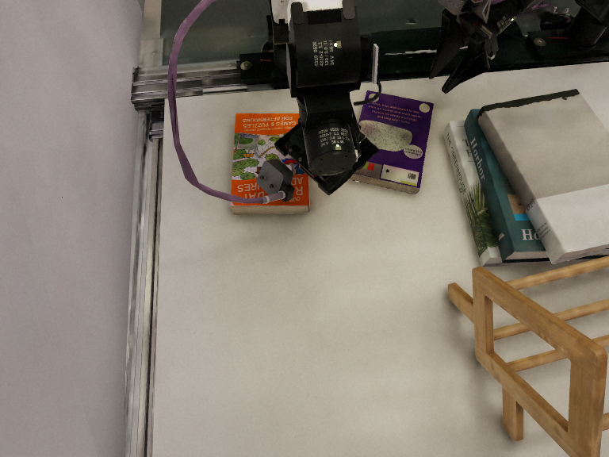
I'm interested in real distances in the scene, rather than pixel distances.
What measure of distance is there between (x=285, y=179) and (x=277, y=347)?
242mm

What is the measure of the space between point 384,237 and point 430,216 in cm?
9.0

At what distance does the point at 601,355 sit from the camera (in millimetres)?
375

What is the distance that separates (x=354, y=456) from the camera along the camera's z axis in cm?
55.4

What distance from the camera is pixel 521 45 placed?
2.962ft

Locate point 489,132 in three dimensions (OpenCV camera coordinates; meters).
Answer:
(0.297, -0.155, 0.683)

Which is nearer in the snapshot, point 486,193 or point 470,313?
point 470,313

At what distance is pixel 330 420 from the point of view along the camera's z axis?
1.882 ft

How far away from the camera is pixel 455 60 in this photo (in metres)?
0.880

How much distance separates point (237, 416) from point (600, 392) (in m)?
0.419

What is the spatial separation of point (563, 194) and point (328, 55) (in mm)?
413

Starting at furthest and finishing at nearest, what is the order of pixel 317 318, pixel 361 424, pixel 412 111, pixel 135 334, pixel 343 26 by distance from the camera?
1. pixel 412 111
2. pixel 135 334
3. pixel 317 318
4. pixel 361 424
5. pixel 343 26

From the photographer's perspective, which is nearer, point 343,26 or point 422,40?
point 343,26

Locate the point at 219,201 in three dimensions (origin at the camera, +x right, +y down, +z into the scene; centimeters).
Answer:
(-14.6, -4.7, 72.9)

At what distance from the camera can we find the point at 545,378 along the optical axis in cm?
60.1

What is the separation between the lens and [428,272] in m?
0.672

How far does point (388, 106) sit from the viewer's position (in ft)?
2.622
